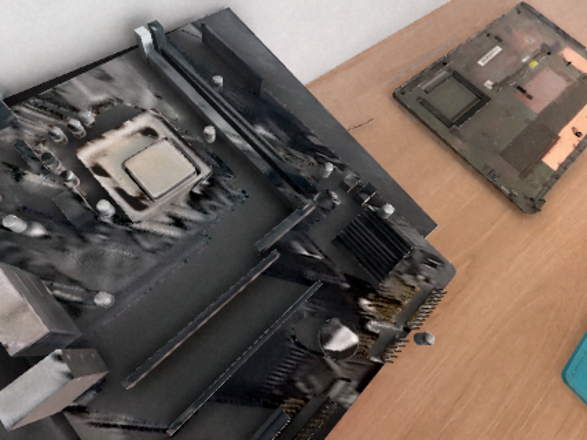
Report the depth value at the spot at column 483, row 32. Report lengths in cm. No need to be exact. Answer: 53
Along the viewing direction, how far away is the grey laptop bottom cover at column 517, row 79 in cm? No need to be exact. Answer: 50
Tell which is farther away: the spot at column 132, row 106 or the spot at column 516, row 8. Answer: spot at column 516, row 8
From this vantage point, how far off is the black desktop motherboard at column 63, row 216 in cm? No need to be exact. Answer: 16
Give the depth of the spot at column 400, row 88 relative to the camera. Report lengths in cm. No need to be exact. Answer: 45
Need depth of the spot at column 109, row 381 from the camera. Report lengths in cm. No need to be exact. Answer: 14
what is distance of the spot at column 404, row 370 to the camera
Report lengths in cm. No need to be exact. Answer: 32
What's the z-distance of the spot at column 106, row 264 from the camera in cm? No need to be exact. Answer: 16
